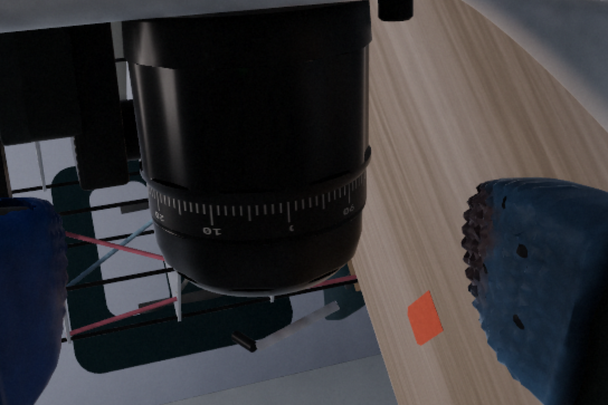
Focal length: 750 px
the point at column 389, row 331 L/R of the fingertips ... right
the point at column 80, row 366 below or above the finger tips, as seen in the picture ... below
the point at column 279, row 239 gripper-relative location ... 3 mm right, 7 mm down, 6 mm forward
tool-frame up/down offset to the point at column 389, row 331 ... 222 mm down
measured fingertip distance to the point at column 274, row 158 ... 11 mm
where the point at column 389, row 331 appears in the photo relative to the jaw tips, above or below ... below
